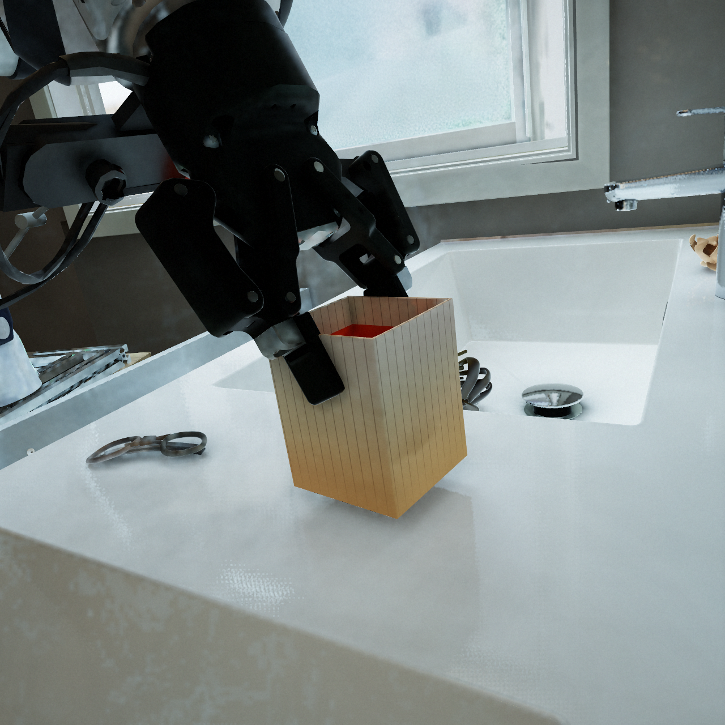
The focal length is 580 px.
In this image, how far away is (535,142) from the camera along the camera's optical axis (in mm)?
974

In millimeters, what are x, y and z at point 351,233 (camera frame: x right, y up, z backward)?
(-5, 62, -282)

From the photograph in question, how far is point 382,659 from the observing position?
7.93 inches

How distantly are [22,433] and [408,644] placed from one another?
0.650 metres

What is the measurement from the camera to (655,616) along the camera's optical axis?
7.93 inches

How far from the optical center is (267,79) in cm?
24.0

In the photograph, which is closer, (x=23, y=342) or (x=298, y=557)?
(x=298, y=557)

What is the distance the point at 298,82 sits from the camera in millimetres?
251

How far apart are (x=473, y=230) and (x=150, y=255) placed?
0.811 meters

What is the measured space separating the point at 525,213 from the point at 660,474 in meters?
0.737

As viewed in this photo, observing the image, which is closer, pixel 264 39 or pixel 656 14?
pixel 264 39

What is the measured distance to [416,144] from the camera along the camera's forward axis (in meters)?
1.080

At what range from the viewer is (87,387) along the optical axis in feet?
2.561

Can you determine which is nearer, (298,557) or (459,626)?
(459,626)

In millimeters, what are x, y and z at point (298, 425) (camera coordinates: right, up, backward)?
(-30, -29, -274)

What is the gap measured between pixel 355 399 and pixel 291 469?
6.8 cm

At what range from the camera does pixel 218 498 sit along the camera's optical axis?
0.317 metres

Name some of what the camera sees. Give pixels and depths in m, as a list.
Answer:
- wooden box [388,360]: 0.235 m
